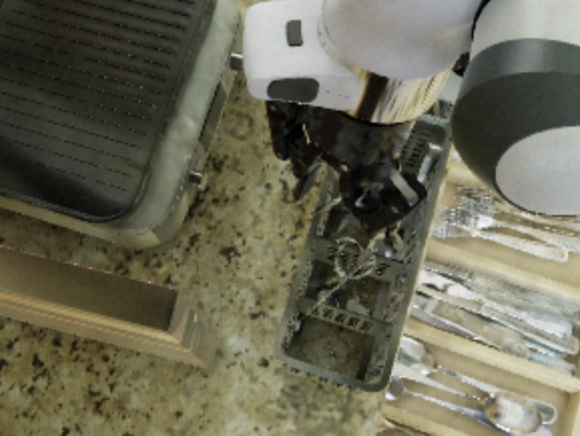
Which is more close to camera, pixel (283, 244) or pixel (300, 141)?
Looks like pixel (300, 141).
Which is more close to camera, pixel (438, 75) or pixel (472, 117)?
Looks like pixel (472, 117).
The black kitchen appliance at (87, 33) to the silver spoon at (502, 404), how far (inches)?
Around 23.0 inches.
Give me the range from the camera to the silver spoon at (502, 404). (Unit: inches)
Looks like 35.9 inches.
